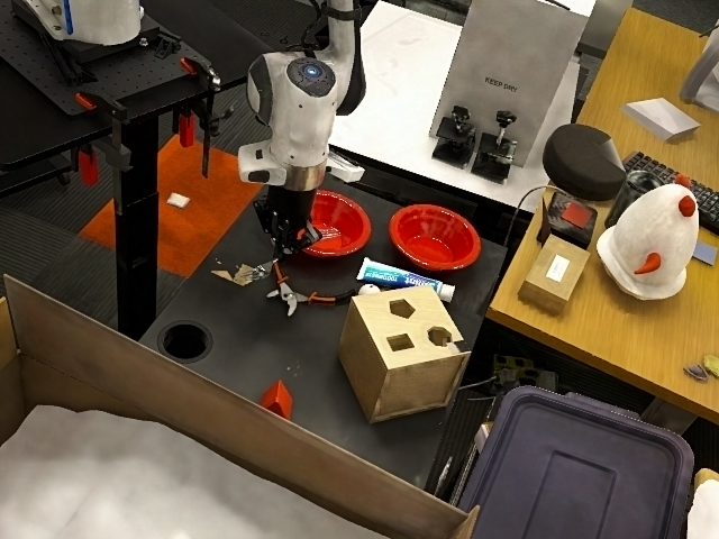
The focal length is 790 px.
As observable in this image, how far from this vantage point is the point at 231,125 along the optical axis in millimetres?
2913

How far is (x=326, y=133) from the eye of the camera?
3.634 feet

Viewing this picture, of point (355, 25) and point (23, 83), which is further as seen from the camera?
point (23, 83)

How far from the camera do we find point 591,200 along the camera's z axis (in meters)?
1.690

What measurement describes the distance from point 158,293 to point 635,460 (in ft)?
5.142

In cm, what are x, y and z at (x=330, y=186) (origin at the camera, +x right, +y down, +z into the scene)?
(-5.8, -16.8, 159.9)

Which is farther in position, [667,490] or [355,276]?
[355,276]

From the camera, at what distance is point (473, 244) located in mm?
1484

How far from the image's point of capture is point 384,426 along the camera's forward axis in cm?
121.5

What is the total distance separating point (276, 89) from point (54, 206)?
159.2 cm

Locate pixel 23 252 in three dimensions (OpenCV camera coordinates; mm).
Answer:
(-983, -51, 2293)

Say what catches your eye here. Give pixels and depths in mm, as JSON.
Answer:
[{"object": "white plush toy", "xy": [655, 222], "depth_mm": 1398}, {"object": "wooden shape sorter cube", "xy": [398, 363], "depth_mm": 1126}, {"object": "tan box", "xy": [556, 273], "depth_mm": 1439}, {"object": "red bowl", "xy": [416, 233], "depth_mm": 1538}, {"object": "round dark case", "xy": [579, 145], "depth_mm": 1729}]

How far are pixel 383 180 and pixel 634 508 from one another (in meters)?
1.918

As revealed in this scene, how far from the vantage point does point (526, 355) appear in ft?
7.791

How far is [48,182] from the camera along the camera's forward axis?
8.261ft

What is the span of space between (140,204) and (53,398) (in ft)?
2.572

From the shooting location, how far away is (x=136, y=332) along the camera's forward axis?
1.895m

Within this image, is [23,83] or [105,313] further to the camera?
[105,313]
